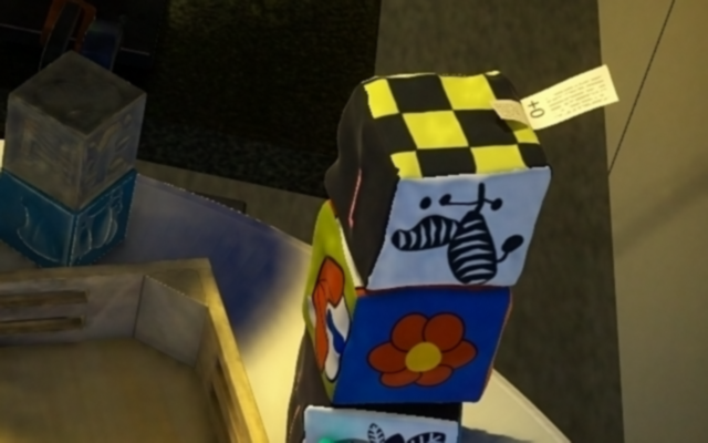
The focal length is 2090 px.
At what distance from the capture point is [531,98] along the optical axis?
97.5 centimetres

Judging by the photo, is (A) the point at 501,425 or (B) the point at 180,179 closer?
(A) the point at 501,425

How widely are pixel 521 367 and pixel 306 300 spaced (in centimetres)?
170.1

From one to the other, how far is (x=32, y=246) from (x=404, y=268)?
0.963 ft

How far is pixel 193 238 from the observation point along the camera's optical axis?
1221 mm

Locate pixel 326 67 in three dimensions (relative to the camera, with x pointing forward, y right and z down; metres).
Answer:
(1.429, -0.019, -0.105)

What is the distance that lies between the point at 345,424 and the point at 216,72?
41.8 cm

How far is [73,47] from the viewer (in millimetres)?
1377

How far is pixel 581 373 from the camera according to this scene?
9.002 ft

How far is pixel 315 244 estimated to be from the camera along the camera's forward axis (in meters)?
1.038

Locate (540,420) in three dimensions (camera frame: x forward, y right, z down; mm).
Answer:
(1169, 104, 111)

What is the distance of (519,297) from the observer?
2.828m

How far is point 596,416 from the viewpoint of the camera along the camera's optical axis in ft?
8.831

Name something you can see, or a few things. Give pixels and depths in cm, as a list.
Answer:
- gray toy block (55, 114): 111.6 cm

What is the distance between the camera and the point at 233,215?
1.243 metres

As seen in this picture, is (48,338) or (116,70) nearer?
(48,338)

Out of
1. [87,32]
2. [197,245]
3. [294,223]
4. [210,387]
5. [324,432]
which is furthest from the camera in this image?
[294,223]

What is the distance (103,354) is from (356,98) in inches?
9.91
